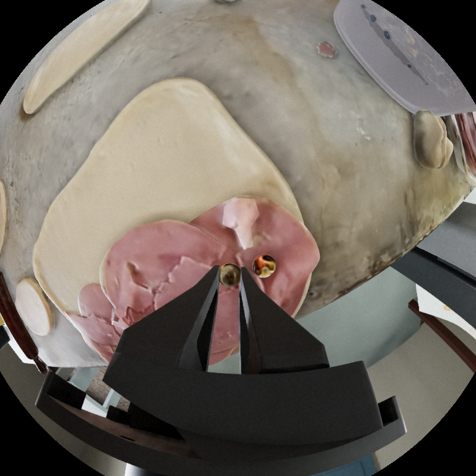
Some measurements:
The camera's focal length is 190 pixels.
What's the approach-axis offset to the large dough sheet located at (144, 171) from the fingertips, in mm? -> 45 mm
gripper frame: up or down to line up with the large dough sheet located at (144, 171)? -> Up
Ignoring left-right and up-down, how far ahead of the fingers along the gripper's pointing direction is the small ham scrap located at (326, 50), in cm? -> 8.0 cm
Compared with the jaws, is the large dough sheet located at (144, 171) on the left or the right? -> Left
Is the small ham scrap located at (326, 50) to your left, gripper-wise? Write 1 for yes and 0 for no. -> 0
